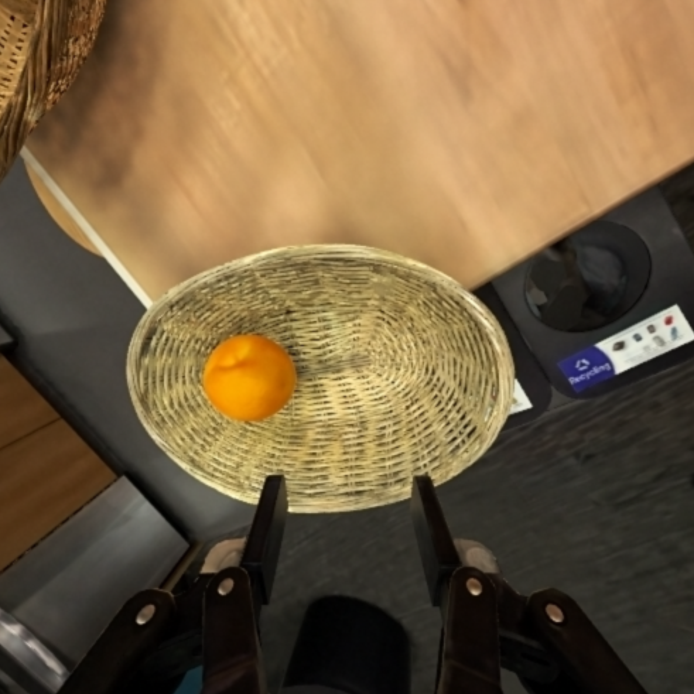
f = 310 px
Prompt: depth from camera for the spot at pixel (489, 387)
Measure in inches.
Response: ~6.5 inches

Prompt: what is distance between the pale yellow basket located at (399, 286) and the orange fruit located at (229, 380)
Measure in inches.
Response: ~4.3 inches

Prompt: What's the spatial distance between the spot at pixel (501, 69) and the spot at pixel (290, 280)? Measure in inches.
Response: ~5.7 inches

